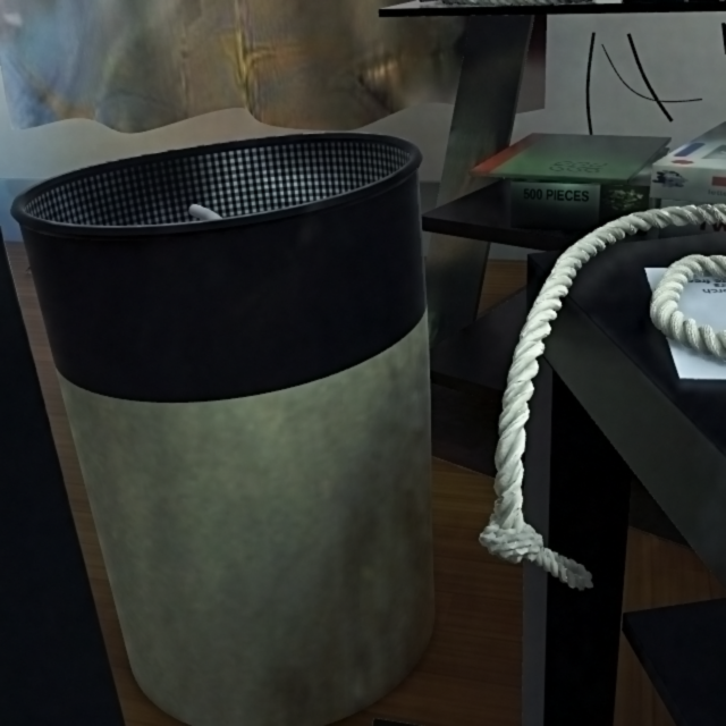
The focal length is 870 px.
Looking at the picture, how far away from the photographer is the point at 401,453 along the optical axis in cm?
71.4

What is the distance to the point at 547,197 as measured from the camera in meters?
1.031

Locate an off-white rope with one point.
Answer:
(709, 339)

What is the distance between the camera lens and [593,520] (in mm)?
519

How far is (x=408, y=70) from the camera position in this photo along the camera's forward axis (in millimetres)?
1520

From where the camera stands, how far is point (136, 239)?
56.3 centimetres

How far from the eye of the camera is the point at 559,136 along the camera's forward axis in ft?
4.001

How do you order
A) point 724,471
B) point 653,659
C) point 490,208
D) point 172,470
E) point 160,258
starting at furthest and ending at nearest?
1. point 490,208
2. point 172,470
3. point 160,258
4. point 653,659
5. point 724,471

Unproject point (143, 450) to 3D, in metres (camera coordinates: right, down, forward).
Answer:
(-0.164, 0.066, 0.645)

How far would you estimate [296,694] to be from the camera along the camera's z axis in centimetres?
74.5

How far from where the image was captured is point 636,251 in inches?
19.08

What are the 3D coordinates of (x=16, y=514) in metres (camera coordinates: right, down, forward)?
(-0.084, 0.036, 0.208)

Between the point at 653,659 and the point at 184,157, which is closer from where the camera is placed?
the point at 653,659

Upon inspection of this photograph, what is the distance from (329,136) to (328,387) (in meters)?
0.289

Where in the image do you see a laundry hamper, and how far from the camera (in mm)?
(266,480), 647 mm

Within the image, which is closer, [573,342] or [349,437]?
[573,342]

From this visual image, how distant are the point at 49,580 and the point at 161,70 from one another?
1.447 meters

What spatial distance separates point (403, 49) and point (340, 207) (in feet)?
3.311

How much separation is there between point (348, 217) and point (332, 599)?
319mm
